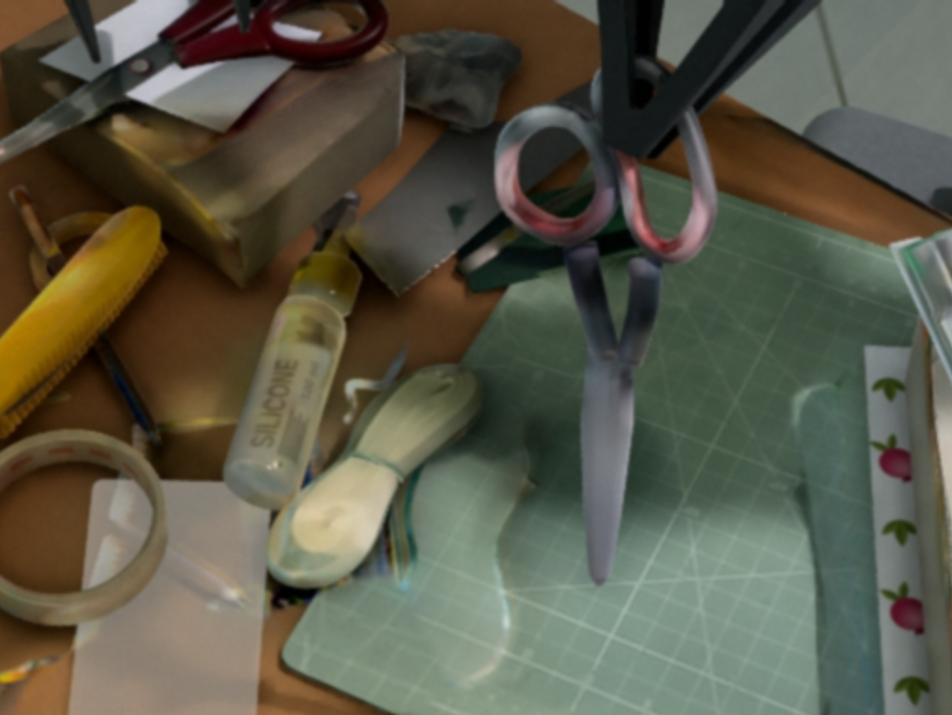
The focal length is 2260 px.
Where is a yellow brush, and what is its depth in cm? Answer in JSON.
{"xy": [42, 346], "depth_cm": 93.9}
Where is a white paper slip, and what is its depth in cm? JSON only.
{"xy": [241, 83], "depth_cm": 101.0}
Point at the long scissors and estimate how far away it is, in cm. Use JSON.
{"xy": [226, 45], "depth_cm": 102.6}
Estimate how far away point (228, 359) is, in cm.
97.5
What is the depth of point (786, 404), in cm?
94.4
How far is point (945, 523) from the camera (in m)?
0.84
